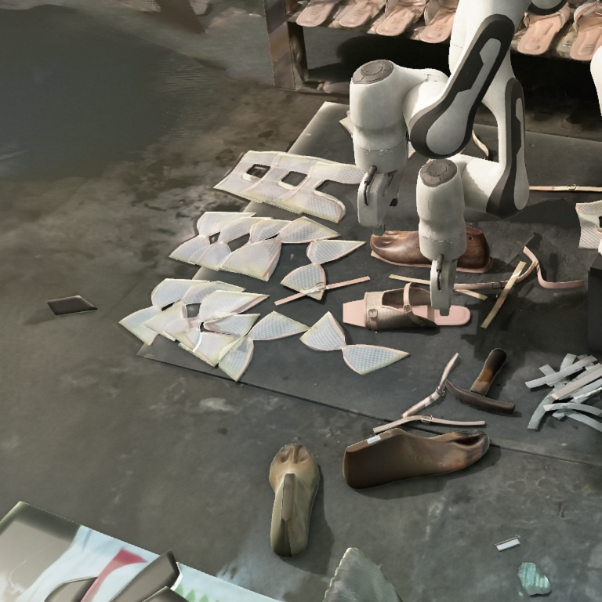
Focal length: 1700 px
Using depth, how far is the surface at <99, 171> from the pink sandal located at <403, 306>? 0.90 meters
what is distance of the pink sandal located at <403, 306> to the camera 3.34 meters
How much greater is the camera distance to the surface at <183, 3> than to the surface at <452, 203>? 1.39 meters
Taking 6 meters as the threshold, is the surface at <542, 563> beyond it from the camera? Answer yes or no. no
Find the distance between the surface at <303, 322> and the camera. 3.34 meters
